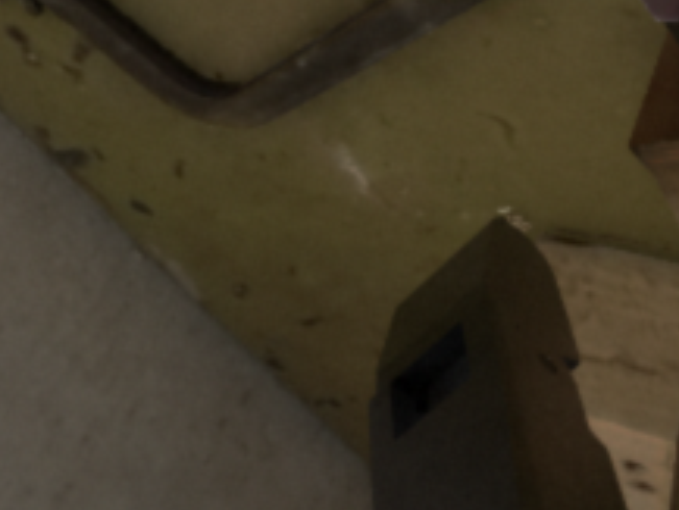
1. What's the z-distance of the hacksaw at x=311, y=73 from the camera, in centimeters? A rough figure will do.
44 cm
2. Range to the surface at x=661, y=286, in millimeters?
449 mm
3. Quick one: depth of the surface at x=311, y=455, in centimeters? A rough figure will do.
68 cm
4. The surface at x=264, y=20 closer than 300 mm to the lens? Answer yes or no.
no
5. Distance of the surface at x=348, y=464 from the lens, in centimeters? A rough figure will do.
70 cm
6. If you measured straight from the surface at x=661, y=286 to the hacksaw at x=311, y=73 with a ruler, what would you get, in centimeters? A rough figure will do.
16 cm
